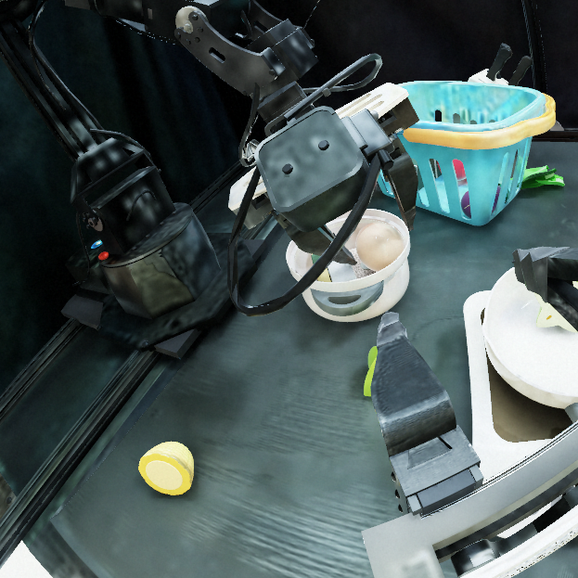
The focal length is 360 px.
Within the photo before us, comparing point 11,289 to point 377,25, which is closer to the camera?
point 11,289

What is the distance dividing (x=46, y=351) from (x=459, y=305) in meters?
0.477

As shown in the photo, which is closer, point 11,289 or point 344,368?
point 344,368

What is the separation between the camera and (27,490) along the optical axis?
0.756ft

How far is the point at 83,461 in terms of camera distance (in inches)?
10.74

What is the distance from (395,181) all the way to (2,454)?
486 mm

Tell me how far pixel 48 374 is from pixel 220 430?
0.903 ft

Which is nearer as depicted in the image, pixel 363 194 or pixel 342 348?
pixel 363 194

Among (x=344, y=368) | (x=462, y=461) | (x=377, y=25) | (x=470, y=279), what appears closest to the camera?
(x=462, y=461)

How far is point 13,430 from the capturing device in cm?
31.9

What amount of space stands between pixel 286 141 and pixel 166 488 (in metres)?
0.242

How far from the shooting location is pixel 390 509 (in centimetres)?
19.2

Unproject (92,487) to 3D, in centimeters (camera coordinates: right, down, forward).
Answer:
(-16.4, 17.7, 24.8)

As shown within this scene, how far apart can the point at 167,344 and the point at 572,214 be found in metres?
0.475

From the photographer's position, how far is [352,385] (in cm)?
27.4

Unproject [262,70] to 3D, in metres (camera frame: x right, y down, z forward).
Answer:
(-0.014, -0.124, 0.179)

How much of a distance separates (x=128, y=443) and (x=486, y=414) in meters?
0.281

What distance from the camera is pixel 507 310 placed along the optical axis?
227mm

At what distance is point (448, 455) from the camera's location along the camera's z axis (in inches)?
3.08

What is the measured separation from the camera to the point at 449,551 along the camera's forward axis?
77 millimetres

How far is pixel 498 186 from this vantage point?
36.3cm

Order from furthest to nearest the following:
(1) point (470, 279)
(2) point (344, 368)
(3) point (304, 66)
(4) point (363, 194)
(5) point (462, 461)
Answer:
(1) point (470, 279), (2) point (344, 368), (3) point (304, 66), (4) point (363, 194), (5) point (462, 461)

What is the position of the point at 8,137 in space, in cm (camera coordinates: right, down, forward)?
(-41.3, -21.6, 38.5)
